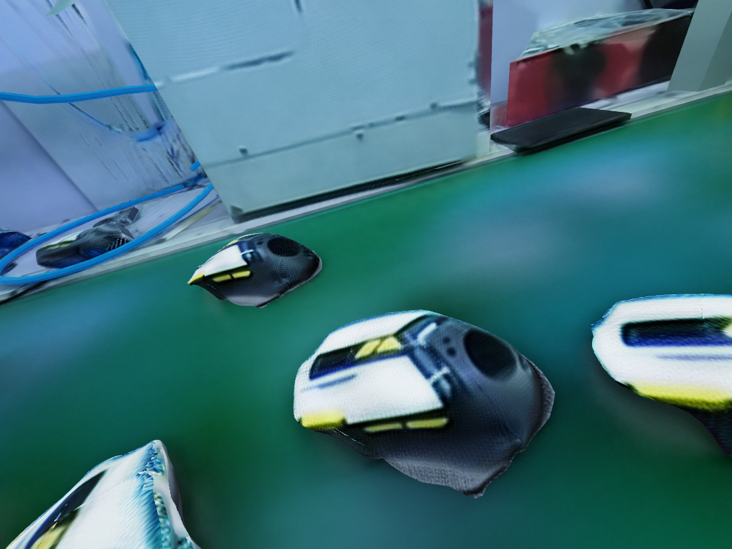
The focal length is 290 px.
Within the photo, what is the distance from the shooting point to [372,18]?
0.272m

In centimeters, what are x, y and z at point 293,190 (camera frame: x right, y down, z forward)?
(-8.8, -10.3, 36.0)

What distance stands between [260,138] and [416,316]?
28.3 cm

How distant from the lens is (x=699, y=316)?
11.4cm

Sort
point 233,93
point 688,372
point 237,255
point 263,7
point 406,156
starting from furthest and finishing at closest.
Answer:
point 406,156, point 233,93, point 263,7, point 237,255, point 688,372

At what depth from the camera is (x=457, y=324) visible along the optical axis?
137mm

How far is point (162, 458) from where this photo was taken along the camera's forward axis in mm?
138

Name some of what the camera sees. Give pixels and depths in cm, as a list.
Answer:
- black phone (557,132): 35.8 cm

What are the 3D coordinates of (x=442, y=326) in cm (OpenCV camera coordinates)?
(3.7, 2.5, 13.5)

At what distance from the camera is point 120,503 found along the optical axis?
4.46 inches

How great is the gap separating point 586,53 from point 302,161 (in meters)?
0.454

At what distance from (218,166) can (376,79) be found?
0.199 metres

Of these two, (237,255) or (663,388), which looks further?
(237,255)

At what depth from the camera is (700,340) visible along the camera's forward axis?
0.349 ft

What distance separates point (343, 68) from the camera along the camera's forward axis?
293 millimetres

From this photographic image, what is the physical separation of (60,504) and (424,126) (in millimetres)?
396

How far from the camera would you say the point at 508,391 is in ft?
0.379

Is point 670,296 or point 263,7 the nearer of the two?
point 670,296
